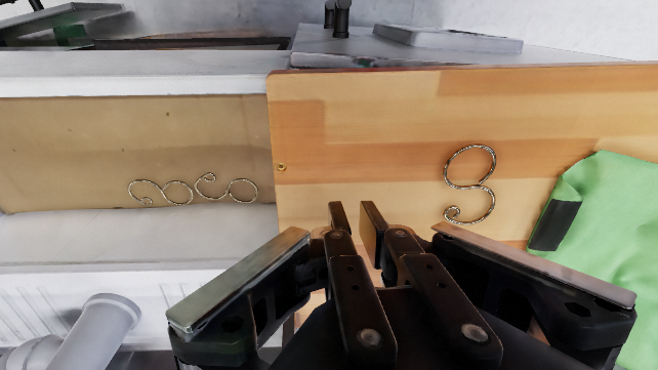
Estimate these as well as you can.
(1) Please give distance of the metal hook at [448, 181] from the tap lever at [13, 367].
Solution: 35.3 centimeters
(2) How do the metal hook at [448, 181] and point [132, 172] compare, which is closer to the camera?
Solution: The metal hook at [448, 181] is closest.
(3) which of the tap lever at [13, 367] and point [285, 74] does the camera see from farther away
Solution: The tap lever at [13, 367] is deeper.
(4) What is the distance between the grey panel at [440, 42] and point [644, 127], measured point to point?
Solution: It comes to 15.7 centimeters.
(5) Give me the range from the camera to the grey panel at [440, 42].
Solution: 27.6 centimeters from the camera.
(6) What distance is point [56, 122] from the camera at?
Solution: About 25.7 centimeters from the camera.
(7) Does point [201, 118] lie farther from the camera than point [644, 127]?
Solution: yes
